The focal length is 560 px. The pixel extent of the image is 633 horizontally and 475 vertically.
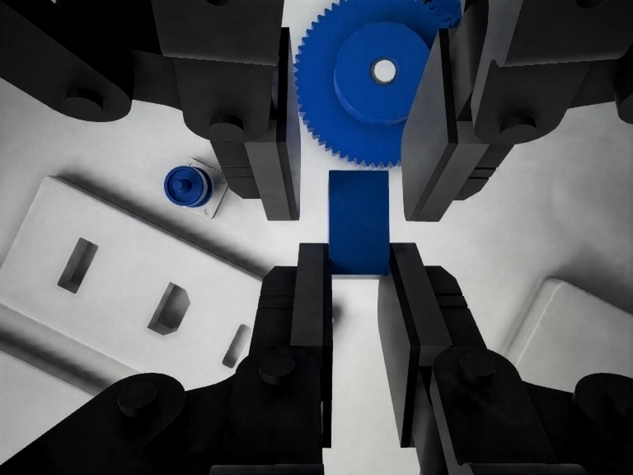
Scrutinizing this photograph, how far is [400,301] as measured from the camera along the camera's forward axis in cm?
9.7

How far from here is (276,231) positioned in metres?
0.209

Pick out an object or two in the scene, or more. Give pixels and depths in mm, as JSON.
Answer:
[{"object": "blue block", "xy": [357, 234], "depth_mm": 110}, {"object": "small blue cylinder", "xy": [185, 191], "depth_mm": 183}]

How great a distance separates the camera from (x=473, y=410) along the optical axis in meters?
0.073

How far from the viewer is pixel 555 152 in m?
0.208

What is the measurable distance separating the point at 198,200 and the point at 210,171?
0.084ft

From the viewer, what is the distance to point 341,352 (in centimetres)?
21.1

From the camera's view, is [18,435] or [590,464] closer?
[590,464]

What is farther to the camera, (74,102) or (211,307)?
(211,307)

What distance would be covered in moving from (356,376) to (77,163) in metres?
0.132

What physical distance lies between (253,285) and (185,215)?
0.038 m

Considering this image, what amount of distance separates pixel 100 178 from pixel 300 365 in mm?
156

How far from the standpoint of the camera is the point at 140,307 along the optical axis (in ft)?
0.663

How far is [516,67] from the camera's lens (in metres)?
0.067

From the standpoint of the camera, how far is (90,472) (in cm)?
6.4

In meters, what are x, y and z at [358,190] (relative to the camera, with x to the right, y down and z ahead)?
(0.008, -0.009, 0.112)

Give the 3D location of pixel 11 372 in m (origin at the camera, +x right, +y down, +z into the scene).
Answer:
(-0.111, 0.049, 0.203)

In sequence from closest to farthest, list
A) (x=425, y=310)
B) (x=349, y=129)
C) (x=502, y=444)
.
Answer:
(x=502, y=444), (x=425, y=310), (x=349, y=129)
